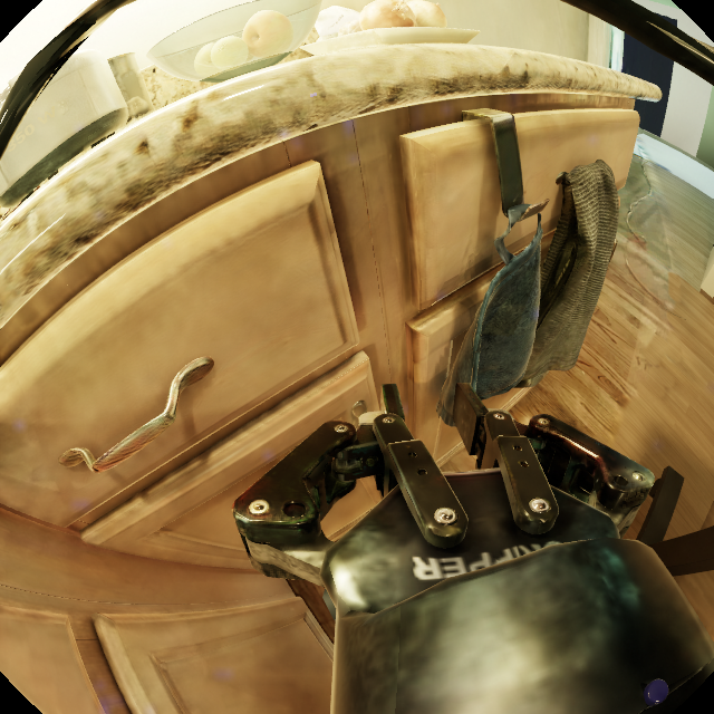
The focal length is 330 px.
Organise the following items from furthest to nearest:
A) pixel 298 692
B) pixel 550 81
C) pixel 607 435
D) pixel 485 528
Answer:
pixel 607 435 > pixel 298 692 > pixel 550 81 > pixel 485 528

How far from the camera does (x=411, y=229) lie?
209 mm

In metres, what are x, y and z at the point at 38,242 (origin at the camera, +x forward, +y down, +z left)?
(0.067, -0.038, 0.106)

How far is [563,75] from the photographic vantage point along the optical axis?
0.14 metres

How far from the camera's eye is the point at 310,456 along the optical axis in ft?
0.33

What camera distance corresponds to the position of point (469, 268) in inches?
9.89

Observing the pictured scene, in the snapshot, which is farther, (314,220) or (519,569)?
(314,220)

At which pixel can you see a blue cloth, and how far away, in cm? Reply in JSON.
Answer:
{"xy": [489, 336], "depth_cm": 30.4}

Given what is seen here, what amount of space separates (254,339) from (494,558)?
16.1 cm

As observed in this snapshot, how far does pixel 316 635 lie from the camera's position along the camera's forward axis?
508 mm

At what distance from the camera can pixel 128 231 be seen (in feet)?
0.38

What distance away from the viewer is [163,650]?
0.18 meters

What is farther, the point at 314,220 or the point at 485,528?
the point at 314,220

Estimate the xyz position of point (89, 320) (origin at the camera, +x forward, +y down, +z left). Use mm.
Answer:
(115, -17, 122)

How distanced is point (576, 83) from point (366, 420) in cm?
28.5

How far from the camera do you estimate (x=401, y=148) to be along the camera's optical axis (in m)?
0.17

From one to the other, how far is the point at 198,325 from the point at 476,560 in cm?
15.5

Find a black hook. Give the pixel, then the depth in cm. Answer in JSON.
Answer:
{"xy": [509, 193], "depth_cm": 19.3}

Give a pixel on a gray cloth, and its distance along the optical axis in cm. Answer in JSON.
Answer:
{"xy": [569, 252], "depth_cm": 29.8}

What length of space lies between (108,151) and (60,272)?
7.2 cm
